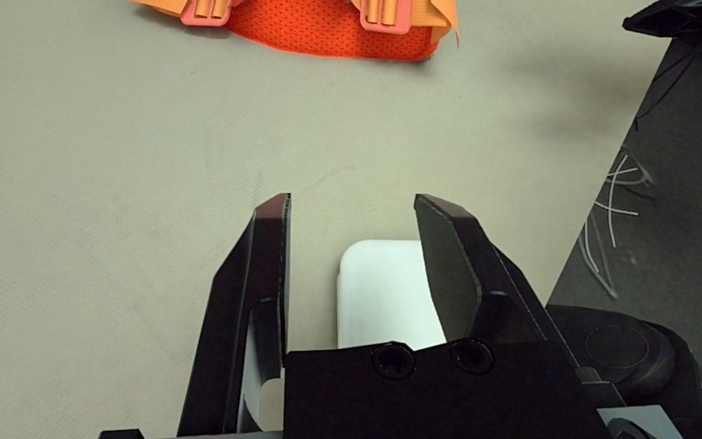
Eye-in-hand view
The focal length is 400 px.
Tell me which is closer to the gripper: the point at (319, 348) or the point at (482, 18). the point at (319, 348)
How much further along its pointing direction must the tool tip go to reach the level of the point at (232, 5) (centimeters)? 24.4 centimetres
Does the end effector need a leftward or rightward shift to align with the point at (232, 5)? left
